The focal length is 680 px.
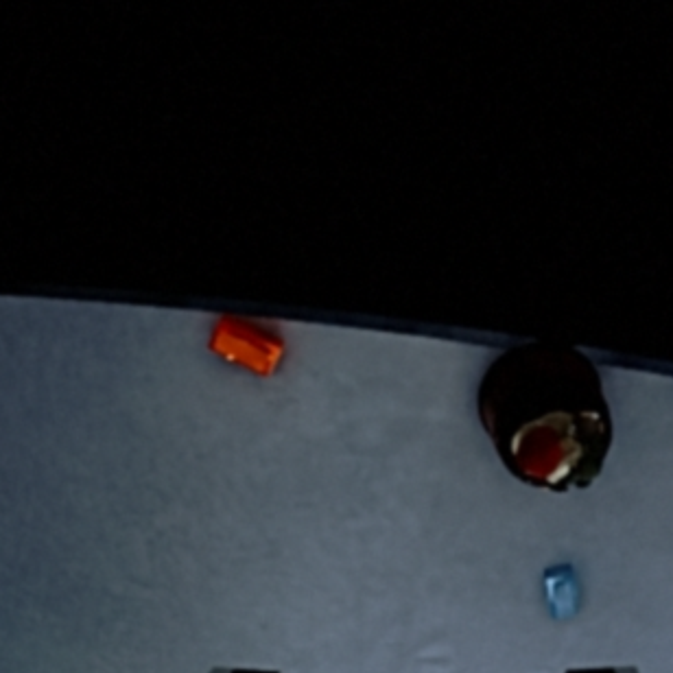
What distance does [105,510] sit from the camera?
0.365 meters

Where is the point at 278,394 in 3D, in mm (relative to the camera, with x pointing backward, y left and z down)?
(-332, 28, 28)

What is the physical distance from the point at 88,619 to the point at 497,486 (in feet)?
0.896

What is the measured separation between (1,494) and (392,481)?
0.766 feet

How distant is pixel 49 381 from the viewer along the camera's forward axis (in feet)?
1.121

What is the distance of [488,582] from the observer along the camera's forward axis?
0.358 meters

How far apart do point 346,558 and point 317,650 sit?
7.6 cm

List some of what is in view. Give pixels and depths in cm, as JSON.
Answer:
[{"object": "chocolate cake", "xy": [549, 394], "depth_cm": 27.0}]

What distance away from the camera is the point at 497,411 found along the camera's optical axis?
28.9 centimetres

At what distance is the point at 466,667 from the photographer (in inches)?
15.02

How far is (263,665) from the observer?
0.395 m

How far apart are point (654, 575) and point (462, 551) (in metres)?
0.118

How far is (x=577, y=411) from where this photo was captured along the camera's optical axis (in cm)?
26.0

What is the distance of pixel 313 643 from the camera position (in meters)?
0.385

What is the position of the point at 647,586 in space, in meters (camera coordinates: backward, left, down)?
(-0.350, -0.182, 0.143)
